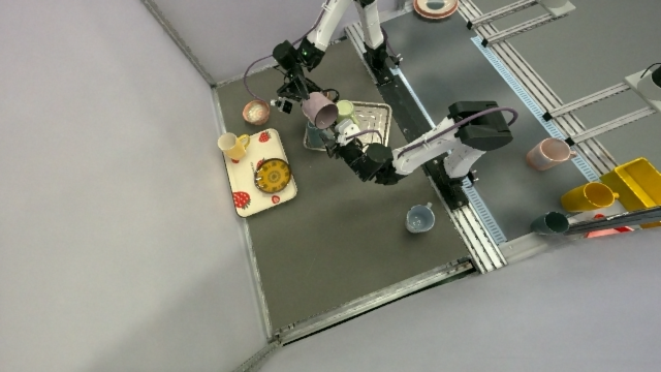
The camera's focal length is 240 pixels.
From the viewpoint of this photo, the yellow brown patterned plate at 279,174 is 39 inches away.
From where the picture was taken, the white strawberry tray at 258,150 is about 41 inches away.
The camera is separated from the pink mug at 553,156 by 34 inches.
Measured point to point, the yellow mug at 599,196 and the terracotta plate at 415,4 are 44 inches apart.
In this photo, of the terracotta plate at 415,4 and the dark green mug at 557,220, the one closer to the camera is the dark green mug.
